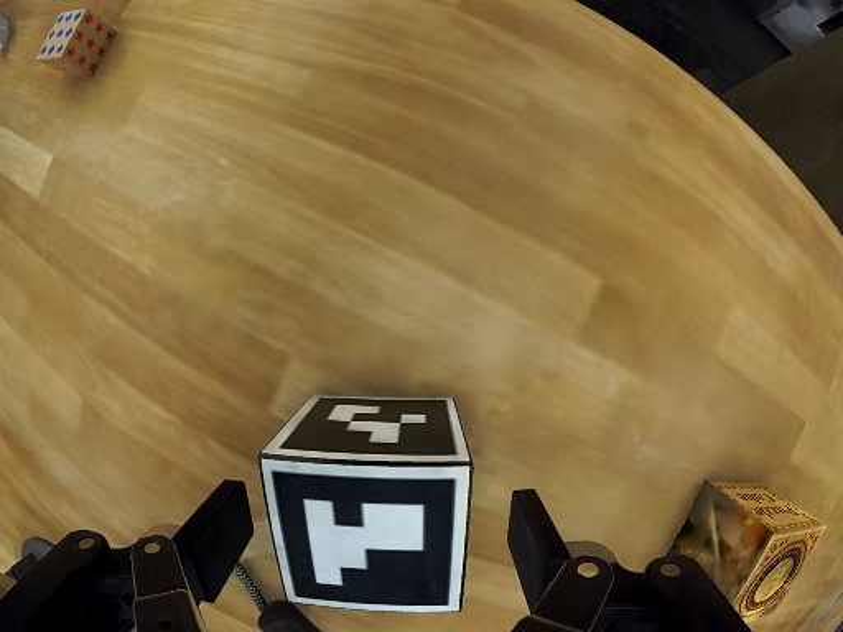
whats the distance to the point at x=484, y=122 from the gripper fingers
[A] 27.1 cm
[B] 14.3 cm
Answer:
B
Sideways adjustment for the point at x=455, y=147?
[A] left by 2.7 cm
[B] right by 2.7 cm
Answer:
B
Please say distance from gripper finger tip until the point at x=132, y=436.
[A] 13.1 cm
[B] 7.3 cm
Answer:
A
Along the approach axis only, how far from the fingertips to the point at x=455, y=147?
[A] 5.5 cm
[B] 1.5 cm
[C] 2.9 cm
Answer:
C
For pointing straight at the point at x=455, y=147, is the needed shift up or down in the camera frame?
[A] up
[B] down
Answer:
A
